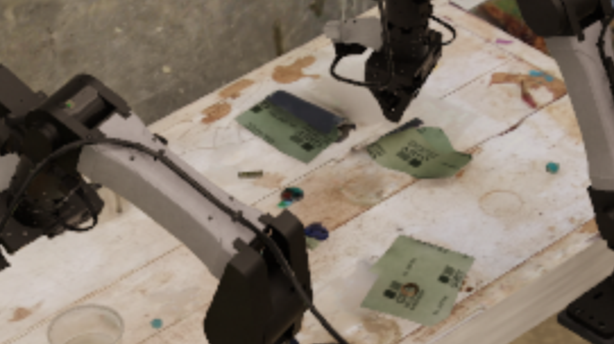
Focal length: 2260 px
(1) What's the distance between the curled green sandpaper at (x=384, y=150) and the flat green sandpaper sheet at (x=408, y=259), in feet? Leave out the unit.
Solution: 0.7
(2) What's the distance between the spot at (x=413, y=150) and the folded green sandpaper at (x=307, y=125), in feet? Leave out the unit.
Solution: 0.5
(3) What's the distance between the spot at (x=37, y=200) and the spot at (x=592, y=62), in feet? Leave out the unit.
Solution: 2.3
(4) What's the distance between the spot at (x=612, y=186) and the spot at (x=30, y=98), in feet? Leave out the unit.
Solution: 2.5
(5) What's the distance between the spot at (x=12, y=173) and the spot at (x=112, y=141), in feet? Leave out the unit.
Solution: 0.7
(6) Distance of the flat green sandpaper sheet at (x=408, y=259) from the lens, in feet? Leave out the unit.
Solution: 9.0
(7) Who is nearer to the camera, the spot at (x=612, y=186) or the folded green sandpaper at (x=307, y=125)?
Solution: spot at (x=612, y=186)
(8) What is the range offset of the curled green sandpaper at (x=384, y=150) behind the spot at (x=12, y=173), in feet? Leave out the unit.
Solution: 2.2
